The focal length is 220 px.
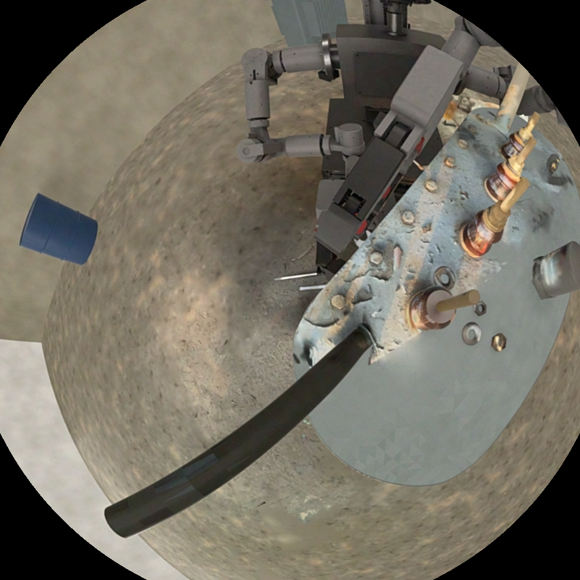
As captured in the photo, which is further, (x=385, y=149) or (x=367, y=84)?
(x=367, y=84)

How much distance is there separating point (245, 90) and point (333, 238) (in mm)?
576

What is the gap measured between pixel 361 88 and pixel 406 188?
0.524 metres

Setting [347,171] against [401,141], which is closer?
[401,141]

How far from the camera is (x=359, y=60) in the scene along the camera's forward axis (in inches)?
13.00

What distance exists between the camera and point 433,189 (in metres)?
0.250

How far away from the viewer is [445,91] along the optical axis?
0.394ft

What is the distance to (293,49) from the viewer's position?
367 mm

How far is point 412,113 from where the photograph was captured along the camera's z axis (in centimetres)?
15.3

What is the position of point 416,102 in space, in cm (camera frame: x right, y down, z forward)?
(12.7, -18.9, 14.2)

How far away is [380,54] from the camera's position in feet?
0.957

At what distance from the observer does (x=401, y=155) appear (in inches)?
7.06

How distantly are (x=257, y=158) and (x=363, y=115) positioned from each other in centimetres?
62.4

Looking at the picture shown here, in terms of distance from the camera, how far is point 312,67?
413 mm

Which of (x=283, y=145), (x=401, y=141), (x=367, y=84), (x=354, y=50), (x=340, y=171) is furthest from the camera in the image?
(x=340, y=171)

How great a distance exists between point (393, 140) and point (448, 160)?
16.6cm

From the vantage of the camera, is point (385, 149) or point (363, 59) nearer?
point (385, 149)

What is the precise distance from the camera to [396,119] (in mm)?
176

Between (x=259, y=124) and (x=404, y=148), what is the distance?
513 millimetres

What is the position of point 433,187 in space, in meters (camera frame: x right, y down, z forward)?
(0.206, -0.148, 0.250)

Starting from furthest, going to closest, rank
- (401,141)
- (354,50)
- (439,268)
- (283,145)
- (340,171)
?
1. (340,171)
2. (283,145)
3. (354,50)
4. (439,268)
5. (401,141)

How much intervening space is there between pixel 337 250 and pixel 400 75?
57.8 cm

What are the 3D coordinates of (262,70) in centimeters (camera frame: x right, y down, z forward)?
(-7.8, -62.4, 41.1)
